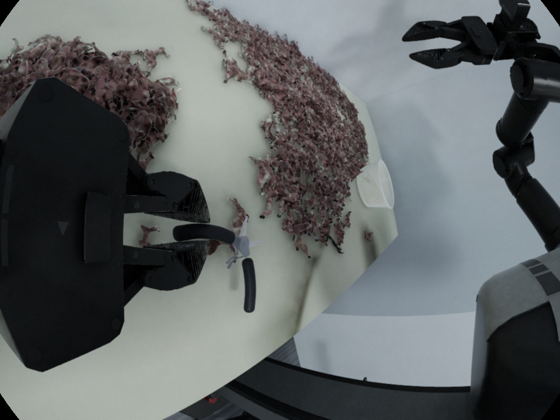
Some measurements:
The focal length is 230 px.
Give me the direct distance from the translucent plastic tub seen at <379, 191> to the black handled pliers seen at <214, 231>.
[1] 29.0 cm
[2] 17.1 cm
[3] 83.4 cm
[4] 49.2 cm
4
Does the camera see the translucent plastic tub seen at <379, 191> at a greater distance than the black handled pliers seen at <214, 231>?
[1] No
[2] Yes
2
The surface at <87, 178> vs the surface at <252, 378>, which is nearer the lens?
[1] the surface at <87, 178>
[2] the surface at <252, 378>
1
